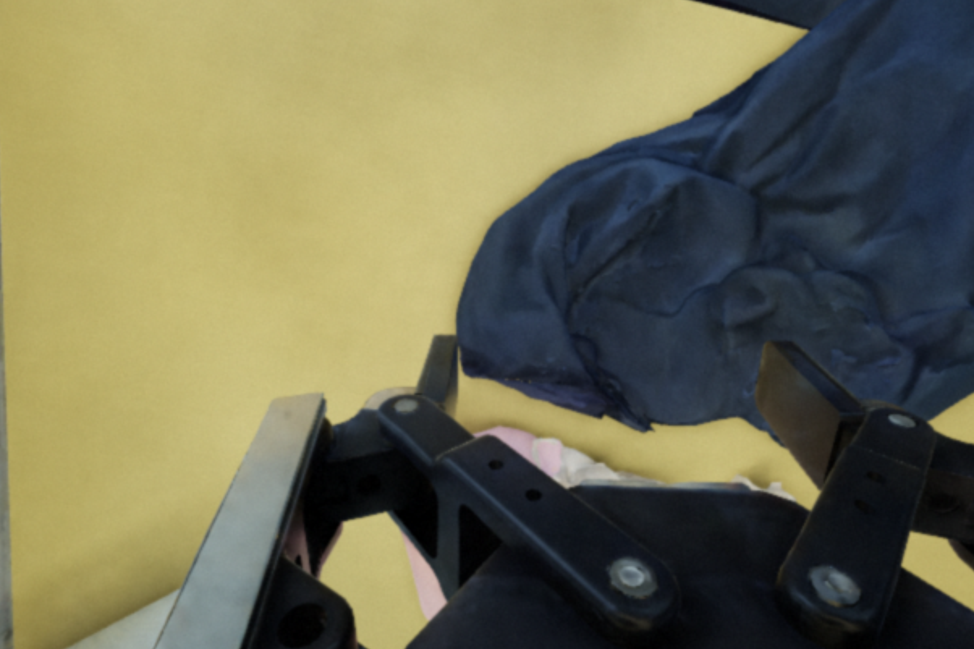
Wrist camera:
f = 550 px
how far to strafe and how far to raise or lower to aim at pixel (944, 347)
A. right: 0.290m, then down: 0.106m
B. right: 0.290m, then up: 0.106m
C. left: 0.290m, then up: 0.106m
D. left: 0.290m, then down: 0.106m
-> A.
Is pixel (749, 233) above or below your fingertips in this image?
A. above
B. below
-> A.
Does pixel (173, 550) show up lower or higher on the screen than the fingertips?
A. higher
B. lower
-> B.
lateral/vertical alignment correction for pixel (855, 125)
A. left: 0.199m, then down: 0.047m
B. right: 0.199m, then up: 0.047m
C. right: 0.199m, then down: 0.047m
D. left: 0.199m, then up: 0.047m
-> B.
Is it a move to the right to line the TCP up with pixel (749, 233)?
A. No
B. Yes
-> B.
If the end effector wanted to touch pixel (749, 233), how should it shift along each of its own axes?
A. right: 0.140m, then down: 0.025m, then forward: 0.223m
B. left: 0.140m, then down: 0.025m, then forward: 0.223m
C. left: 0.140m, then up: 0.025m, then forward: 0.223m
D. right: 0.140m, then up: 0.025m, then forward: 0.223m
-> A.
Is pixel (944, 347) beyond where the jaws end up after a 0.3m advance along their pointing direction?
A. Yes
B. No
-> B.
